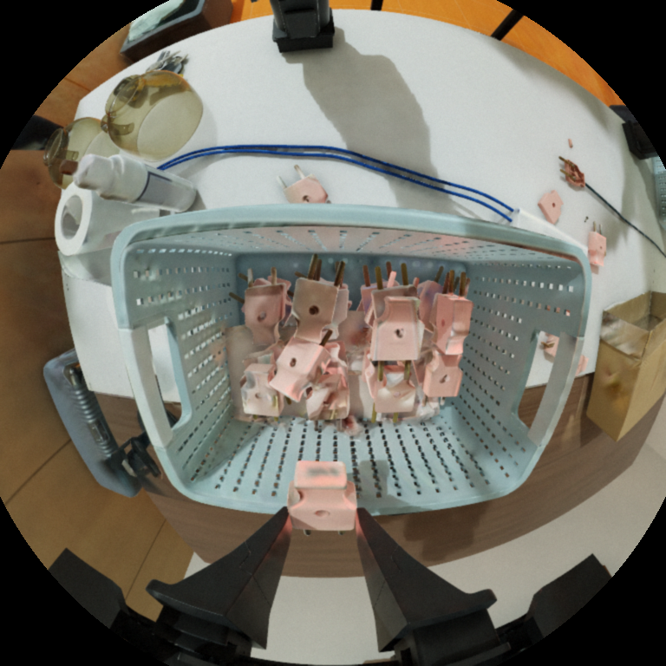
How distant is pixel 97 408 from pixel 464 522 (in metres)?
0.938

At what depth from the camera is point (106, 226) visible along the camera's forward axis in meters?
0.138

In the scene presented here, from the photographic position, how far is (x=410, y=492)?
0.151m

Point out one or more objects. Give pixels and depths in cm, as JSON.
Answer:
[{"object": "amber glass container", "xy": [171, 109], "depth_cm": 13.4}, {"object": "cardboard box", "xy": [620, 366], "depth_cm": 20.3}, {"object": "pink plug", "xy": [322, 481], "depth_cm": 9.0}, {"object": "cylindrical container", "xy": [132, 178], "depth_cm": 11.5}]

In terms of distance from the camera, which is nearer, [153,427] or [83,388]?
[153,427]

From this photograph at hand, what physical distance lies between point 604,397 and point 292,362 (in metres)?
0.487

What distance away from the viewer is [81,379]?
425 mm

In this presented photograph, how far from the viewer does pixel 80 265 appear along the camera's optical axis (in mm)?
153

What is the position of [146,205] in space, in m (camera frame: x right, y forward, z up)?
(-0.155, 0.155, 0.106)

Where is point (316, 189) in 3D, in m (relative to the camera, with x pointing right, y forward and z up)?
(-0.014, 0.194, 0.122)

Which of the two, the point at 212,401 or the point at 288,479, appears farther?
the point at 212,401

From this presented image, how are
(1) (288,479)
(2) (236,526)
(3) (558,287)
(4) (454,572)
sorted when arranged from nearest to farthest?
1. (3) (558,287)
2. (1) (288,479)
3. (2) (236,526)
4. (4) (454,572)

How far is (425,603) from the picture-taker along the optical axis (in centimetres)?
3.7

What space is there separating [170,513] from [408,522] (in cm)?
50.3

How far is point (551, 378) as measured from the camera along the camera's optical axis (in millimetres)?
120

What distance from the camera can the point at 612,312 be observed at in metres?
0.233

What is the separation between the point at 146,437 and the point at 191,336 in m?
0.237

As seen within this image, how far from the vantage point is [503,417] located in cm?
16.8
